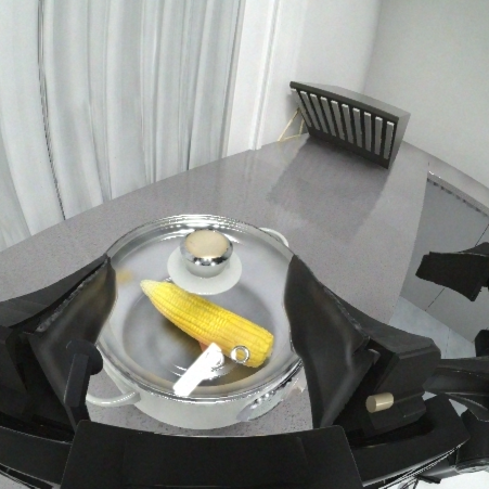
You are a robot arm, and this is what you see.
The pale pot at pixel (x=213, y=414) lies ahead of the gripper tips, along the gripper axis, by 0.017 m.
Centering the claw on the spot at pixel (x=463, y=269) means moving it 0.211 m right and 0.028 m down.
Depth aside, aligning with the spot at pixel (x=98, y=419) needs a move of 0.143 m left and 0.240 m down.
The spot at pixel (x=189, y=269) is positioned to the gripper's left.
